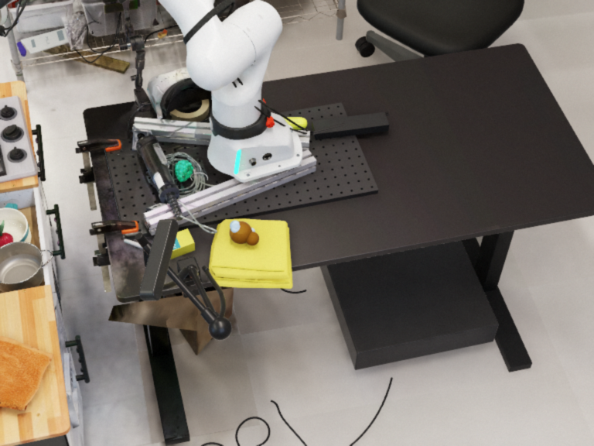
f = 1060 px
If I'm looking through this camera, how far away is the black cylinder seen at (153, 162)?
Approx. 2.48 m
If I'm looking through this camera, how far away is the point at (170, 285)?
Approx. 2.22 m
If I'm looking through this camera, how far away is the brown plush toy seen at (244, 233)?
Approx. 2.36 m
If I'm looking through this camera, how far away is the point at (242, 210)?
Approx. 2.47 m
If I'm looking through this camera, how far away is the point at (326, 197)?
Approx. 2.51 m
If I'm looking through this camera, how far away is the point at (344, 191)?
Approx. 2.52 m
